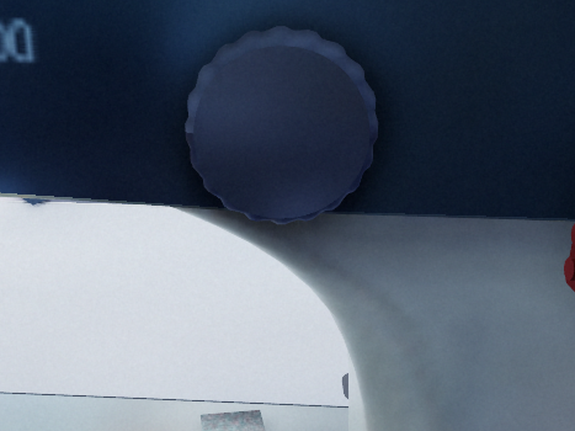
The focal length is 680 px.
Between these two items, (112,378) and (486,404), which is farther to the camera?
(112,378)

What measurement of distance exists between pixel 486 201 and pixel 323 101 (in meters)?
0.038

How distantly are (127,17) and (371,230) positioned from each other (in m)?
0.062

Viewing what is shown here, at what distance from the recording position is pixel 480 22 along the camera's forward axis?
0.383ft

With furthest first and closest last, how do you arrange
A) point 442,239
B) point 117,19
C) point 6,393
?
1. point 6,393
2. point 442,239
3. point 117,19

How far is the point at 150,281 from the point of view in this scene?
0.418 metres

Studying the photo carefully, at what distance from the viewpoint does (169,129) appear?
12.2 centimetres

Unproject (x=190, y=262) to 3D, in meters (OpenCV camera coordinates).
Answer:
(-0.065, 0.031, 0.447)

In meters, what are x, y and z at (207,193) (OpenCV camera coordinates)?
(-0.015, -0.004, 0.127)

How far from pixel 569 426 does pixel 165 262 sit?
1.070ft

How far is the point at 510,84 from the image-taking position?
120mm

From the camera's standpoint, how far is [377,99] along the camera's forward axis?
0.121 meters

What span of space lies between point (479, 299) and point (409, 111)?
4.5cm

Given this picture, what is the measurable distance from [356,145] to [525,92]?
0.031m

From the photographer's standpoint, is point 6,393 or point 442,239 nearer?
point 442,239

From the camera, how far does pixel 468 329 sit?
0.144 m

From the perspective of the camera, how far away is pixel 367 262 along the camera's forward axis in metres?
0.139

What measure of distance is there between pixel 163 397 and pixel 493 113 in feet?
0.759

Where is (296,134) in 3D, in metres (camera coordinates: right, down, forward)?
(0.001, -0.014, 0.115)

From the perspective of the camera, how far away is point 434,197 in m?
0.128

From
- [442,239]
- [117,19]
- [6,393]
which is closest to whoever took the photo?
[117,19]

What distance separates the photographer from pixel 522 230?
138mm

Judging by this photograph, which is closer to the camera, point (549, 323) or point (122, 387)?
point (549, 323)
